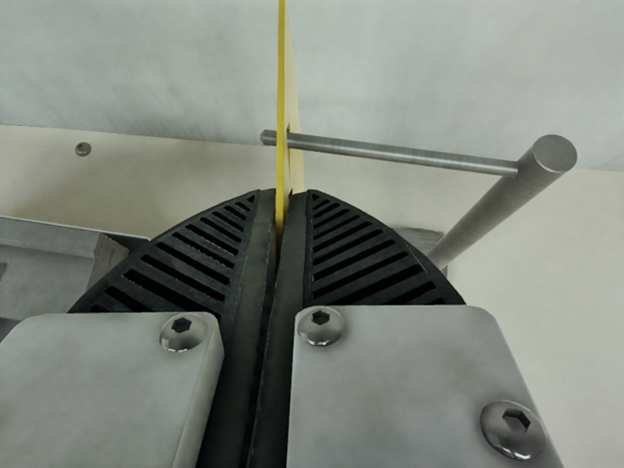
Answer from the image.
* **distance camera to the metal stand at (556, 158):** 0.112 m
* **larger camera distance point (145, 229) or point (84, 345):** point (145, 229)
* **depth to point (99, 145):** 0.359 m
